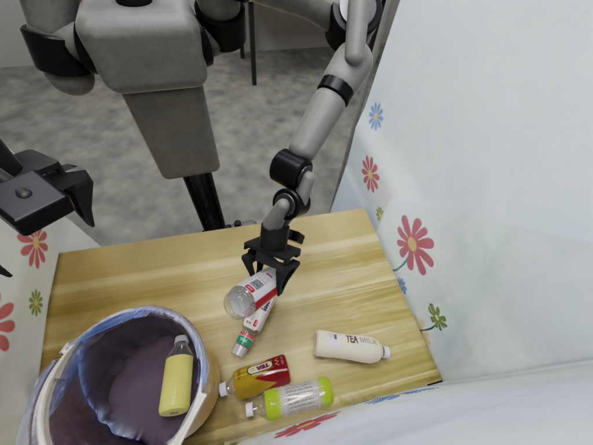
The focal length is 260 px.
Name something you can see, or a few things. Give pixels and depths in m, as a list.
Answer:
- cream milk tea bottle (348, 347): 0.689 m
- lime green bottle (288, 404): 0.609 m

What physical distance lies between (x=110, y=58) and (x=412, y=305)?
961 mm

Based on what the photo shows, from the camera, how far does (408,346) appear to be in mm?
761

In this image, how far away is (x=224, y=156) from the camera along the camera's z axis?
214.4 cm

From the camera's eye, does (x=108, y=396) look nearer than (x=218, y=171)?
Yes

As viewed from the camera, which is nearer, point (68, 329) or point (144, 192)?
point (68, 329)

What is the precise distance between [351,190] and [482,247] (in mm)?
647

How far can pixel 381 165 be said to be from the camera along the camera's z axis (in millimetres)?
860

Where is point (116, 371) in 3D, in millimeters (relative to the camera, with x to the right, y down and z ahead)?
(-392, 323, 562)

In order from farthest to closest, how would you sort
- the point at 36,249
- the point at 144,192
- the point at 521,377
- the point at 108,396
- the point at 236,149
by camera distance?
the point at 236,149 → the point at 144,192 → the point at 36,249 → the point at 108,396 → the point at 521,377

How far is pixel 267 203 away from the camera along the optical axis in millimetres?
1925

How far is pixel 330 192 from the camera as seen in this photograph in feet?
6.687

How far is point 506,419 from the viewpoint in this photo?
0.205m

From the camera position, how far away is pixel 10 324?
576mm

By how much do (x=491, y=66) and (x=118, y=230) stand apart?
198.4 cm

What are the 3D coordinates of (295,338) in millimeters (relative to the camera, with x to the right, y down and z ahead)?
(-4, 333, 745)

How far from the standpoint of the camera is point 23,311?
62.5 cm

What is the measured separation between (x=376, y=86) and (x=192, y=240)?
2.601 ft
